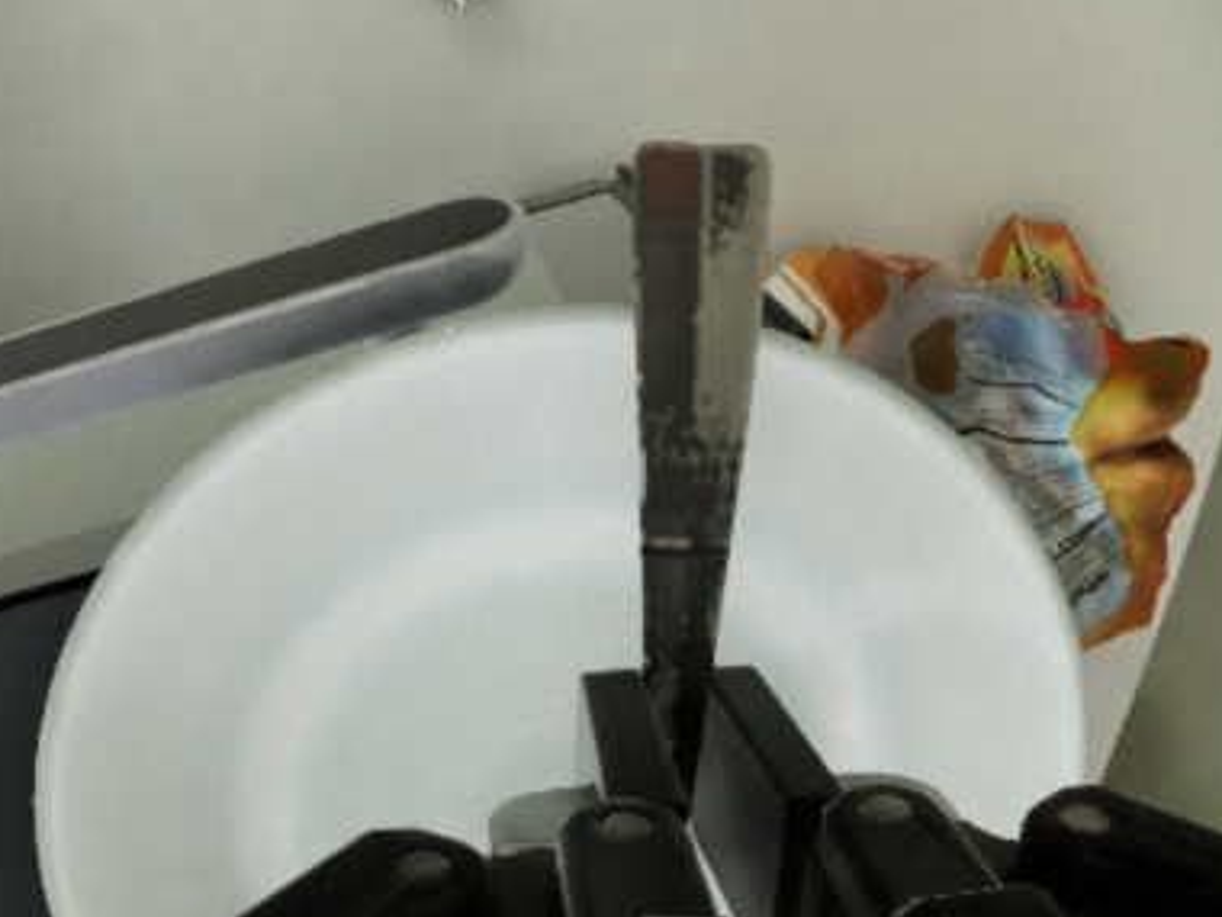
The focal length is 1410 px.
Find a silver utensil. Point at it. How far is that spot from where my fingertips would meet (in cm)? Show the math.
Where the fingertips would meet: pixel (663, 745), depth: about 16.7 cm
Silver utensil: pixel (683, 320), depth: about 14.9 cm
Ahead = object depth - fingertip depth = 14.9 - 16.7 = -1.8 cm
Right of the fingertips: about -0.1 cm
Down from the fingertips: about -5.0 cm
Straight-line distance = sqrt(ahead^2 + right^2 + down^2) = sqrt((-1.8)^2 + (-0.1)^2 + (-5.0)^2) = 5.3 cm
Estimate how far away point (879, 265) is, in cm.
37.9
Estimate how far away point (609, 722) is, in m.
0.149
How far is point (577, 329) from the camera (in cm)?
20.0
